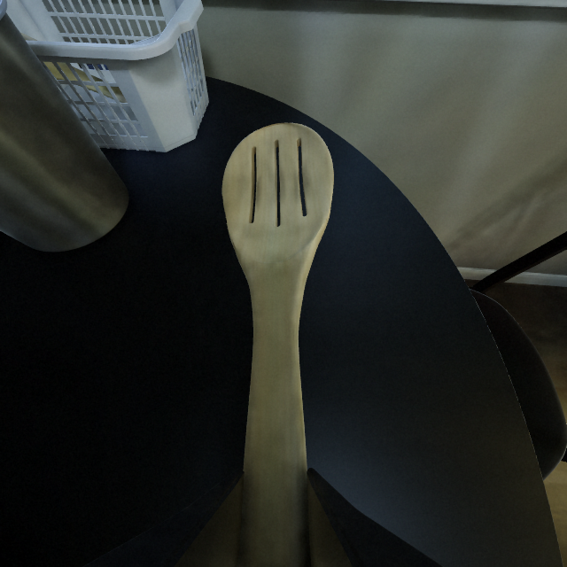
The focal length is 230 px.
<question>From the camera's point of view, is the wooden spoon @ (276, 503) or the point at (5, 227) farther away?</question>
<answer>the point at (5, 227)</answer>
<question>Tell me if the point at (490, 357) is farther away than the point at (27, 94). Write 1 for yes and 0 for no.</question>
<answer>1</answer>
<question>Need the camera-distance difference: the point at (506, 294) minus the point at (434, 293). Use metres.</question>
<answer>0.826 m</answer>
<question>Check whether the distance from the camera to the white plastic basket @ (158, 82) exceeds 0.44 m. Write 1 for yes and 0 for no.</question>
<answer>0</answer>
